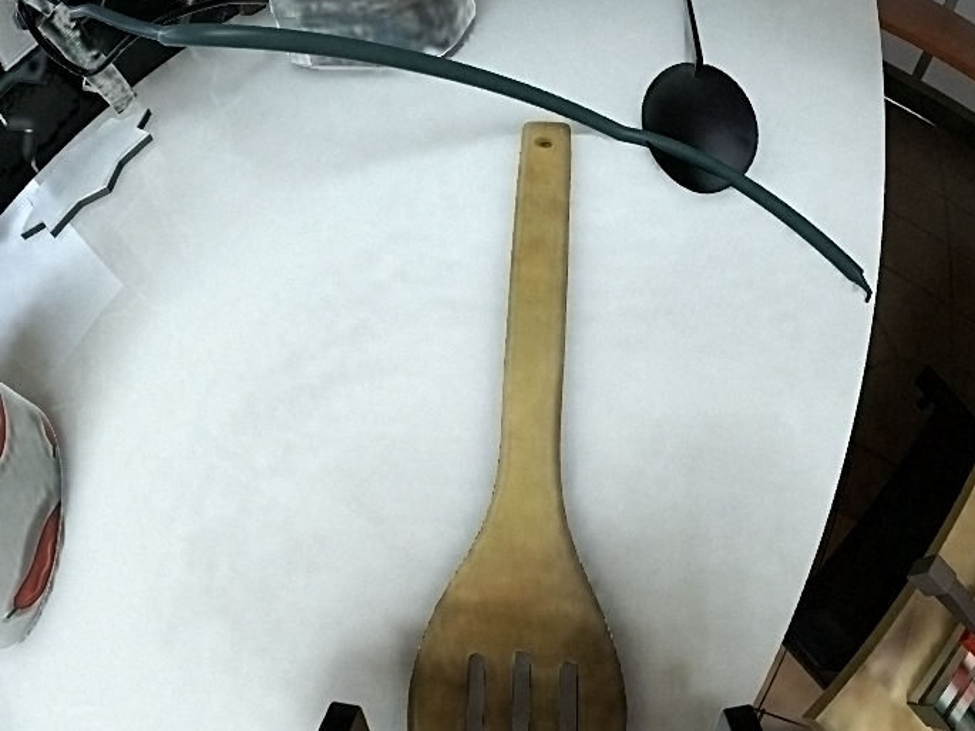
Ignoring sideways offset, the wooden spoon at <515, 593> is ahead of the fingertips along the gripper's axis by 31 mm.
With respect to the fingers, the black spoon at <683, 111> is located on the right.
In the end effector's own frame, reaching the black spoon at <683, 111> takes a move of 79 mm to the right, 195 mm up and 188 mm forward.
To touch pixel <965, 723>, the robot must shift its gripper 333 mm to the right, 220 mm down and 73 mm forward.
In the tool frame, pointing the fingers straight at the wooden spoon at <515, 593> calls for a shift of 7 mm to the left and 14 mm up.
